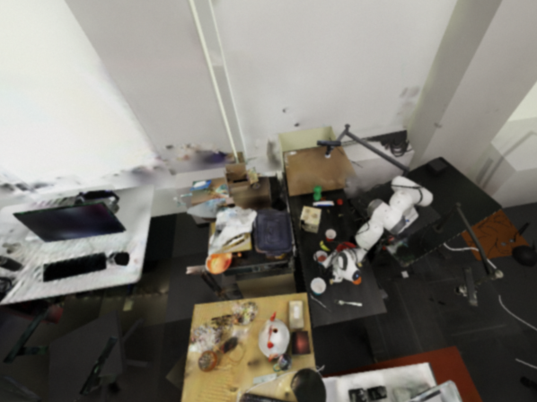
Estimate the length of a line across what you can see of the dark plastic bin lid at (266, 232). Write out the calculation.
Physical span ~ 27.2 cm
Edge pixels: (254, 234), (290, 231)
Span in the image = sqrt((290 - 254)**2 + (234 - 231)**2) = 36 px
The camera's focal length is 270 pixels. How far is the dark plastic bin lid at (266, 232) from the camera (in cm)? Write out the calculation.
Distance = focal length * physical span / span in the image = 270 * 27.2 / 36 = 204.0 cm
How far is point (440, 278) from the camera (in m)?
2.597
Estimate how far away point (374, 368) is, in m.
2.168
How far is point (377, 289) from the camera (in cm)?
185.6
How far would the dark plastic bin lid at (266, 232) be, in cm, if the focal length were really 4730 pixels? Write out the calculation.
Distance = focal length * physical span / span in the image = 4730 * 27.2 / 36 = 3573.8 cm
